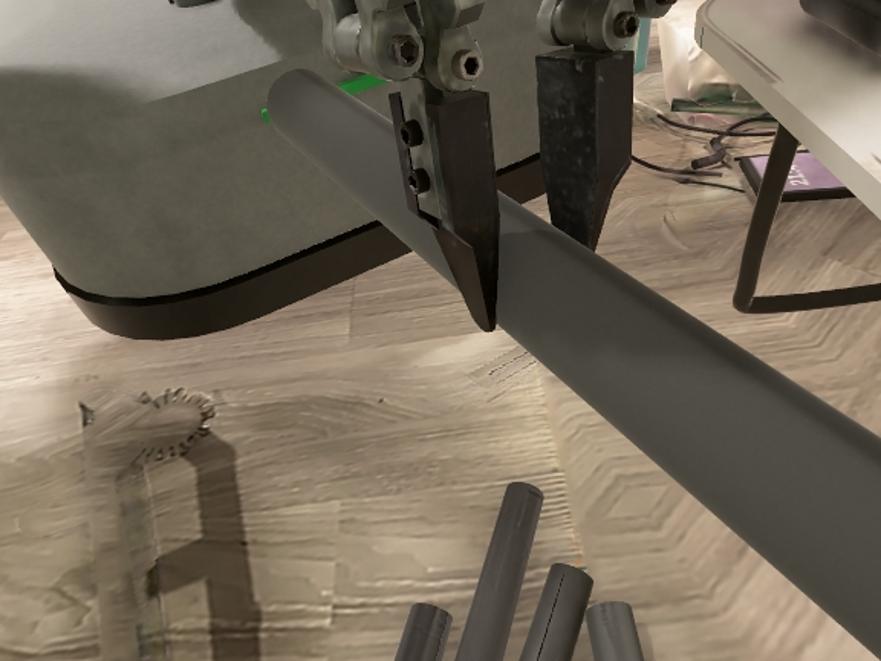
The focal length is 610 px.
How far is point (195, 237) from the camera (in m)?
0.476
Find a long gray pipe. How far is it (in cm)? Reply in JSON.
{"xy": [863, 505], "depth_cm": 9.3}
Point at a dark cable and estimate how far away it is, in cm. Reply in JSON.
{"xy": [702, 161], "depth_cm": 70.4}
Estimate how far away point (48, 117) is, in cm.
42.0
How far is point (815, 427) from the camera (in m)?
0.103
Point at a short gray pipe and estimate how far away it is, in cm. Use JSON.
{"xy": [432, 641], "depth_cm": 35.9}
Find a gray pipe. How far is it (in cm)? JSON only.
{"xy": [555, 631], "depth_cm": 35.1}
